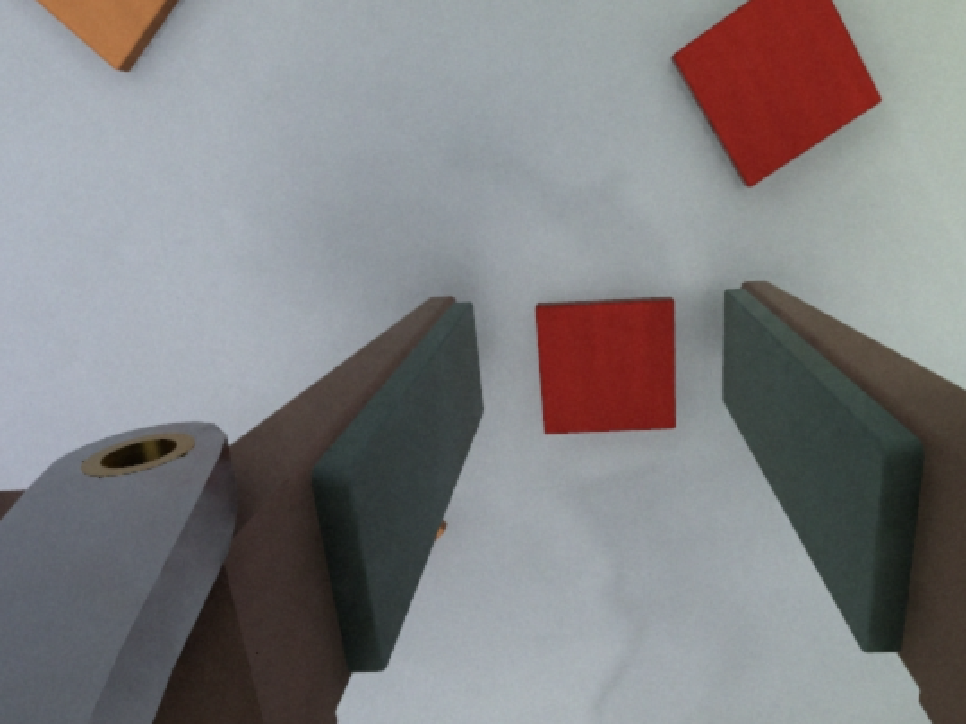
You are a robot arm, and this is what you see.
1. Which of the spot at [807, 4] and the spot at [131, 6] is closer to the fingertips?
The spot at [807, 4].
